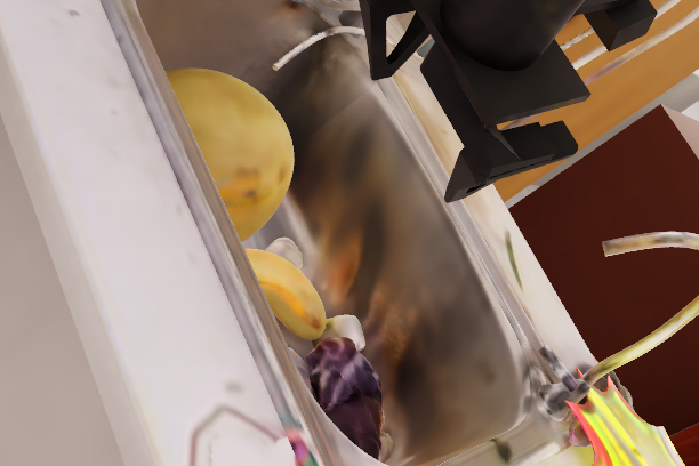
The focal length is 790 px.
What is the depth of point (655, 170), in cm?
215.7
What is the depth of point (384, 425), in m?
0.800
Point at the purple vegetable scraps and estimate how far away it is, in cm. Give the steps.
Location: (331, 367)
Endpoints: (332, 337), (348, 395)
Apparent span = sqrt((348 - 332)**2 + (395 - 337)**2) = 60 px
Real span ~ 6.1 cm
Depth = focal length * real span / apparent span = 790 * 6.1 / 60 = 80.3 cm
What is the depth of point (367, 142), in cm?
83.8
